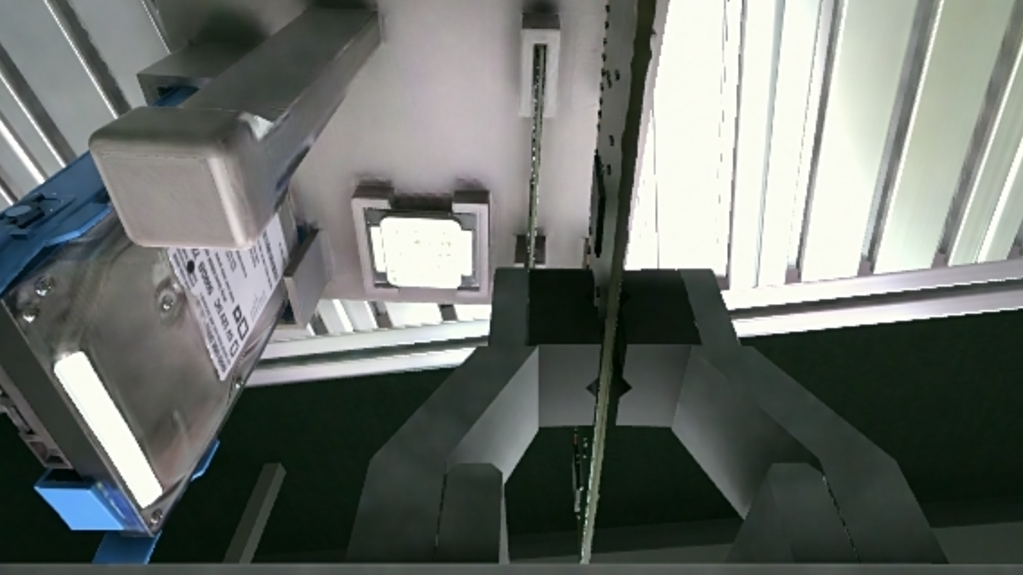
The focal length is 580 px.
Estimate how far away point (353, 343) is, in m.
0.358
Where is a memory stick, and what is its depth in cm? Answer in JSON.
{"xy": [537, 159], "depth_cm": 24.4}
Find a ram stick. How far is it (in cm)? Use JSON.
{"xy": [631, 67], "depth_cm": 5.3}
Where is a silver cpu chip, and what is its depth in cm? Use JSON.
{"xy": [445, 249], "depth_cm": 29.0}
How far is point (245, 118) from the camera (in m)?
0.133
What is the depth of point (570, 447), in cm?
178.0
